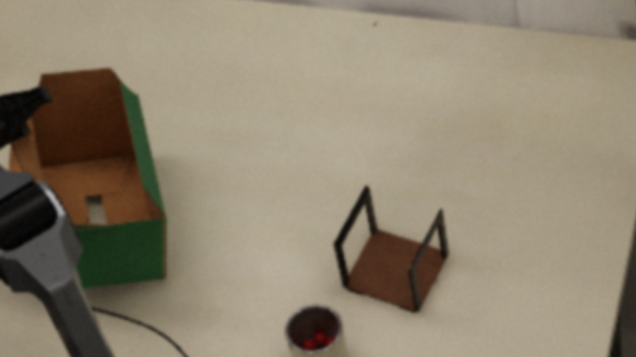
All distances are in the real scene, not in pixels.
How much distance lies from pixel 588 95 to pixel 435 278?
0.35 m

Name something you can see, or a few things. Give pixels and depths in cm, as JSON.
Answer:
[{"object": "metal cup", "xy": [307, 324], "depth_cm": 270.0}, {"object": "stand", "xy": [407, 276], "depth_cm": 277.1}]

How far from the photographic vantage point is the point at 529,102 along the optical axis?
114.95 inches

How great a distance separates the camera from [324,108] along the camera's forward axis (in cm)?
296.0

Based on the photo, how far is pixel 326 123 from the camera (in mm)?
2945

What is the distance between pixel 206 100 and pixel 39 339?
1.380 feet

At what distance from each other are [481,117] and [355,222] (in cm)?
23.2

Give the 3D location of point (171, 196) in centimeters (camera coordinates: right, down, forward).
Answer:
(-19.5, 2.5, 290.6)

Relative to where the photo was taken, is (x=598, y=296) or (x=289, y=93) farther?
(x=289, y=93)

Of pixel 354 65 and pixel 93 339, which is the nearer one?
pixel 93 339

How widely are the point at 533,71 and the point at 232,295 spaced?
20.49 inches

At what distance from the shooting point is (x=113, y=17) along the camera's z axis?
10.191ft

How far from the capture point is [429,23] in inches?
119.05

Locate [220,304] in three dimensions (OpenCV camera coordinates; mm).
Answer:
(-124, 161, 2794)

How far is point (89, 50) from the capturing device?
307.5 cm

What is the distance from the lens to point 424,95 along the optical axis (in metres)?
2.95

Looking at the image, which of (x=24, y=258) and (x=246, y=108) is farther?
(x=246, y=108)

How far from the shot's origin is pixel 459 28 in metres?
3.01
